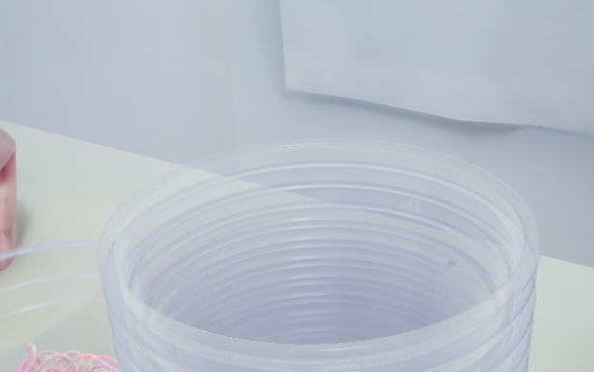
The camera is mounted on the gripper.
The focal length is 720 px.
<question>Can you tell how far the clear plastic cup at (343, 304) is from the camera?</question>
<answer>0.21 meters.</answer>
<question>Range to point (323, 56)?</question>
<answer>1.41 meters.</answer>
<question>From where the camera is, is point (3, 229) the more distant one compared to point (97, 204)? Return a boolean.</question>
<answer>False</answer>
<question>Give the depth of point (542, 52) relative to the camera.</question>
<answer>1.16 meters.</answer>
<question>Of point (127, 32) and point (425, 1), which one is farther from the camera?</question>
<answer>Point (127, 32).</answer>
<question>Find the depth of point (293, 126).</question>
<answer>1.52 meters.</answer>
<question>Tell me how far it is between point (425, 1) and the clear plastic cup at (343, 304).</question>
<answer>1.11 meters.</answer>
